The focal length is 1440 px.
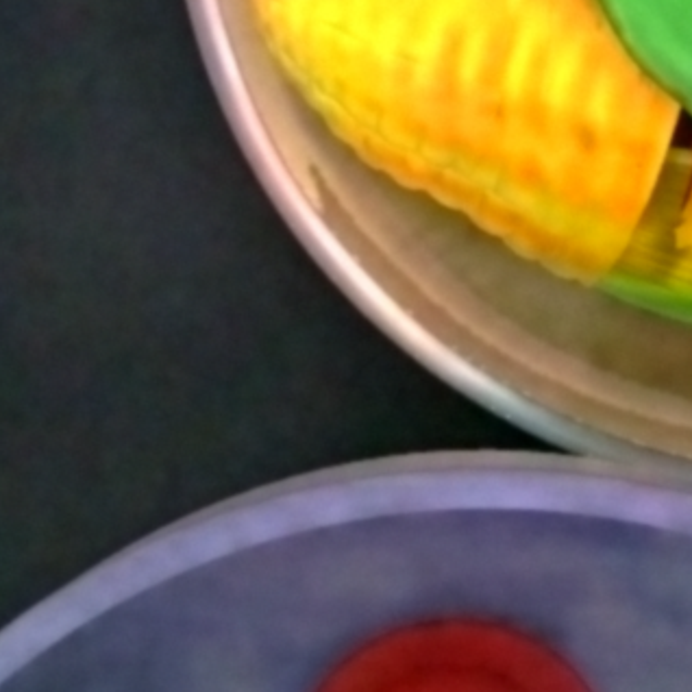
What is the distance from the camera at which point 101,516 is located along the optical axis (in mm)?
164

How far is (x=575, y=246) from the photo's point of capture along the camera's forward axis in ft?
0.41

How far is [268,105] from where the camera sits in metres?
0.13

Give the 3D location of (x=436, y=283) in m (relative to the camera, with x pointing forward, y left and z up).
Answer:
(0.145, -0.009, 0.006)

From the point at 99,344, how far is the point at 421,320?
47 millimetres

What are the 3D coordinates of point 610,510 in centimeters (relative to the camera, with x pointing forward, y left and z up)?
(10.5, -2.0, -1.2)

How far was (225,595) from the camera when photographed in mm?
144

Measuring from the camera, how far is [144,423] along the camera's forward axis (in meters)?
0.16

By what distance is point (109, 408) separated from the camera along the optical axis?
0.536 ft

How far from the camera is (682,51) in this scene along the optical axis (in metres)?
0.11

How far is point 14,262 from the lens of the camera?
163 mm

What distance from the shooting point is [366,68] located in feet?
0.39

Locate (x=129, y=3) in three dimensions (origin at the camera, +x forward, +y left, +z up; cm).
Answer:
(16.1, 2.4, 3.8)
